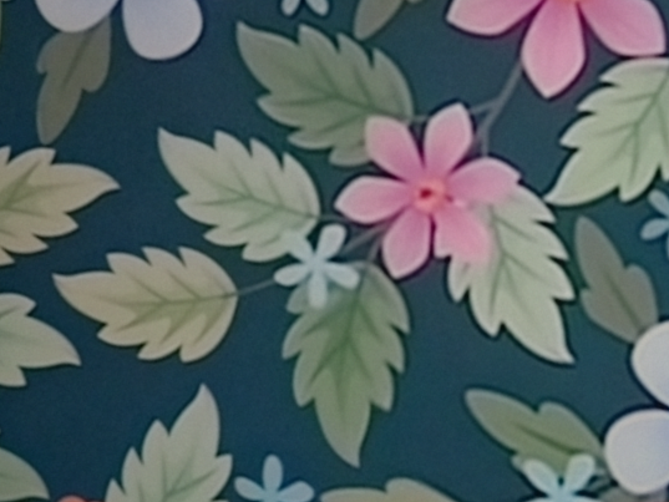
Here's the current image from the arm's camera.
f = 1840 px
The estimated depth of pixel (247, 289) from the camera is 74.1 cm.
The direct distance between pixel (470, 446) and pixel (329, 56) works out to 16.7 cm.
The estimated depth of pixel (146, 439) from the camera is 73.9 cm.
The estimated distance from pixel (247, 289) to pixel (252, 233) is 2.3 cm.
The distance from the camera to pixel (252, 233) is 74.2 cm.
Measured point to point, pixel (146, 439) and pixel (20, 467) are 5.1 cm apart.
The z-distance from the camera to pixel (470, 446) is 73.6 cm.
The camera depth at pixel (20, 467) is 74.0 cm.
